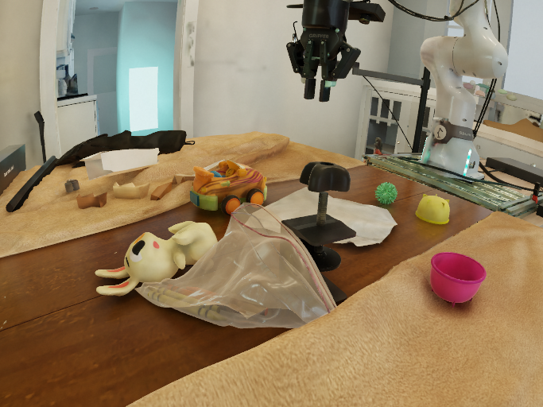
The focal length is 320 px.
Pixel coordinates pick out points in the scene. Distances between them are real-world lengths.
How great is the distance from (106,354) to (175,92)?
2107 mm

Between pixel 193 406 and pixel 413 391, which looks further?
pixel 413 391

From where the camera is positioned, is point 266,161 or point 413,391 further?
point 266,161

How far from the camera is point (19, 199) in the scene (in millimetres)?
499

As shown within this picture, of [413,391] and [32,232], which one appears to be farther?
[32,232]

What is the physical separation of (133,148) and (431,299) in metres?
0.736

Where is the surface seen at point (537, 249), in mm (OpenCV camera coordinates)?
(409, 59, 369)

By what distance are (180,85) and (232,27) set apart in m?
0.546

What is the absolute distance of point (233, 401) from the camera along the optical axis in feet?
0.516

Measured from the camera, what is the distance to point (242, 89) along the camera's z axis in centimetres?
222.7

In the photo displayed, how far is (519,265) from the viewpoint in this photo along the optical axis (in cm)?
32.4

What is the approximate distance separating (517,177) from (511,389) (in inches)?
53.50

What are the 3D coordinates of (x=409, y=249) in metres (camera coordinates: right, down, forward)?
(0.179, 0.057, 0.384)

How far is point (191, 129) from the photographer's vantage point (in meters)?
2.102

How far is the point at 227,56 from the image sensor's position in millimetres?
2077

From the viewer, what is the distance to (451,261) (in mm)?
298

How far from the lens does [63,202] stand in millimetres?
497
